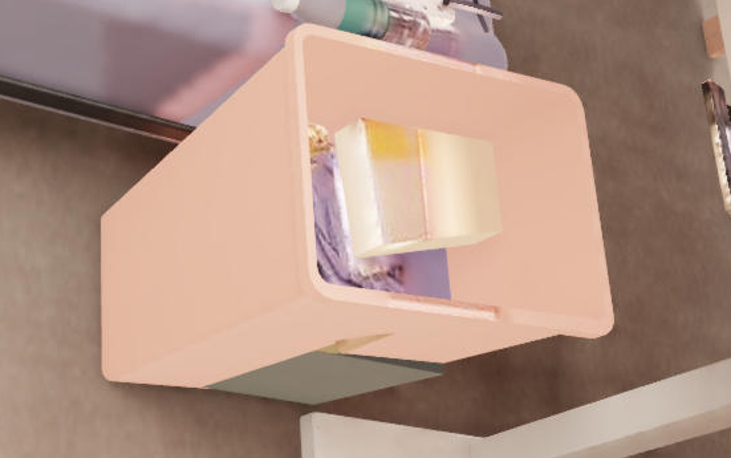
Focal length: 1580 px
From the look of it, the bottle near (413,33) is 155 centimeters from the camera.
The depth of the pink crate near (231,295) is 149 centimeters.
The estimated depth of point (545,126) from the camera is 172 centimeters.
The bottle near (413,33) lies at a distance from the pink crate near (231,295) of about 31 centimeters.
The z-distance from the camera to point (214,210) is 155 centimeters.
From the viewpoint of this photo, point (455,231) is 164 centimeters away.
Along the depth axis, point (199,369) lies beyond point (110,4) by 26 centimeters.
